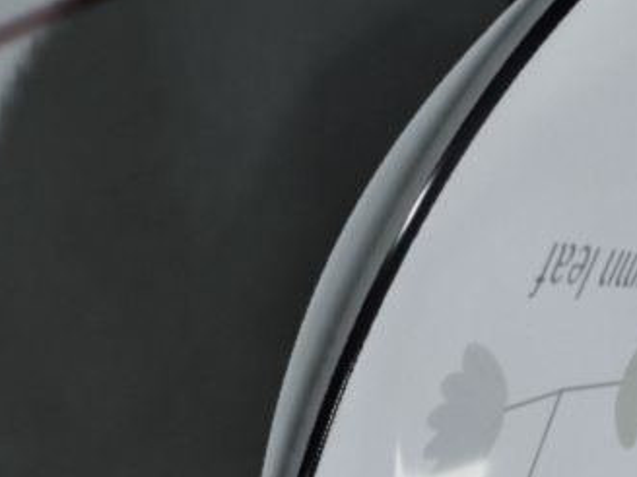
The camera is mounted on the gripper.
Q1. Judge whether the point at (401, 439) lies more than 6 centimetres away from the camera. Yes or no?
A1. Yes.

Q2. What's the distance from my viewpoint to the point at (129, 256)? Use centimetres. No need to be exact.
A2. Approximately 9 centimetres.

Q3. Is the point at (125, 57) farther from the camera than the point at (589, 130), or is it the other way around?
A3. The point at (589, 130).

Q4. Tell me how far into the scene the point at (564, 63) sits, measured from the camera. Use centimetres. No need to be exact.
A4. Approximately 8 centimetres.

